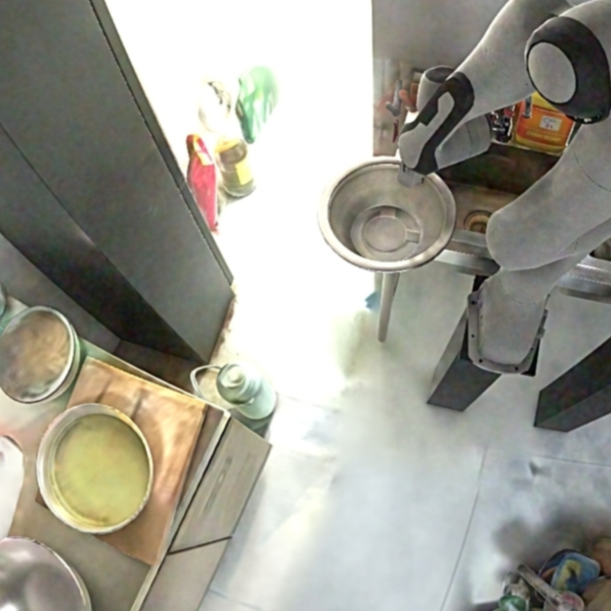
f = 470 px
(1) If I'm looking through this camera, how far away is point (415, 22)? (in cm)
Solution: 103.9
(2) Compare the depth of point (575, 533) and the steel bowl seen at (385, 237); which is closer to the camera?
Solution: steel bowl seen at (385, 237)
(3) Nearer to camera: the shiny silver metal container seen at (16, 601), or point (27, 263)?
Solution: shiny silver metal container seen at (16, 601)
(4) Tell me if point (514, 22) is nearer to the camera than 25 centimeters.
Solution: no
